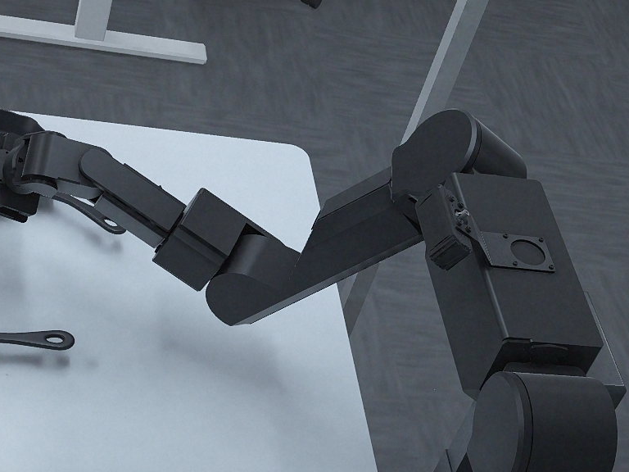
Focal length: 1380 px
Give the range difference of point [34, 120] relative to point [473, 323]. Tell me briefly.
That's about 0.7m.

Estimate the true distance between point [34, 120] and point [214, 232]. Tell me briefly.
Somewhere around 0.5m.

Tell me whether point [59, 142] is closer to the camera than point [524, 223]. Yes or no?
no

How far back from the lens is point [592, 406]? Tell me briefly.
Depth: 1.3m.

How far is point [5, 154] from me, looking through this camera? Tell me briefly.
Approximately 1.9m.

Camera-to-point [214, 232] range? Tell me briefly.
I'd estimate 1.8m.

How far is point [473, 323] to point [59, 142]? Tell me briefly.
I'd say 0.6m.

